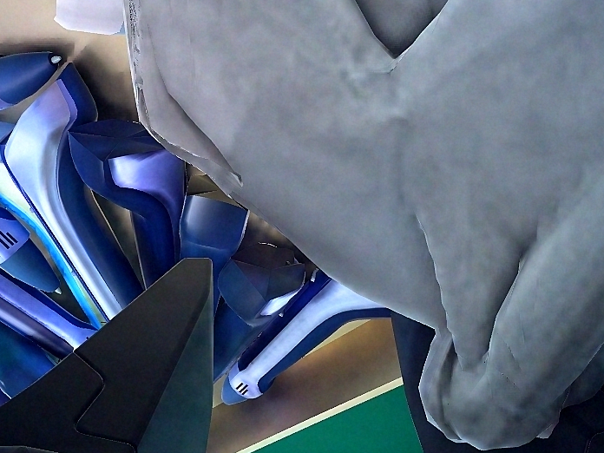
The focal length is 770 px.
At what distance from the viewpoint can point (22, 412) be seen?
0.062 m

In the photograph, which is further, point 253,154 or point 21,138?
point 21,138

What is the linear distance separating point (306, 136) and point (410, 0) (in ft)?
0.042

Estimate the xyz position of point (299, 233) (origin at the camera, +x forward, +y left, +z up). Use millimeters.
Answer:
(74, 0, -1)

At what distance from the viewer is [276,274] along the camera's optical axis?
1.099 ft

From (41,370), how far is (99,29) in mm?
283

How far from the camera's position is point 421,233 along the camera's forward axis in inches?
2.51

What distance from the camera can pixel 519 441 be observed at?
0.208 feet

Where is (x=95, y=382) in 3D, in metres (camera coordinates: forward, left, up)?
(0.068, 0.019, -0.014)

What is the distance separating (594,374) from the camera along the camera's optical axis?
67 mm

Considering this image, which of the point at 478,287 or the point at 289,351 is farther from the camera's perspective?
the point at 289,351

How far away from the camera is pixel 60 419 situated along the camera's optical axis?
2.42 inches

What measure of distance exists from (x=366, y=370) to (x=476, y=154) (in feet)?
0.982

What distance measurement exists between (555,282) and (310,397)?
13.01 inches

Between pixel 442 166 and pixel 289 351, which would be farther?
pixel 289 351

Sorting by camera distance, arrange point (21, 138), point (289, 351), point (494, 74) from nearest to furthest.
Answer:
point (494, 74)
point (21, 138)
point (289, 351)

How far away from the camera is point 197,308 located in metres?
0.087

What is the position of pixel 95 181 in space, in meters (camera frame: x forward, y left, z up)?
(0.300, 0.081, 0.018)

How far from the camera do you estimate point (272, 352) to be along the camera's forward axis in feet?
1.258

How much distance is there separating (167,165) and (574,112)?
27.8cm

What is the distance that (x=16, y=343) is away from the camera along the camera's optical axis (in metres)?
0.379

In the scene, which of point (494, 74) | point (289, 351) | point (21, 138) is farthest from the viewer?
point (289, 351)
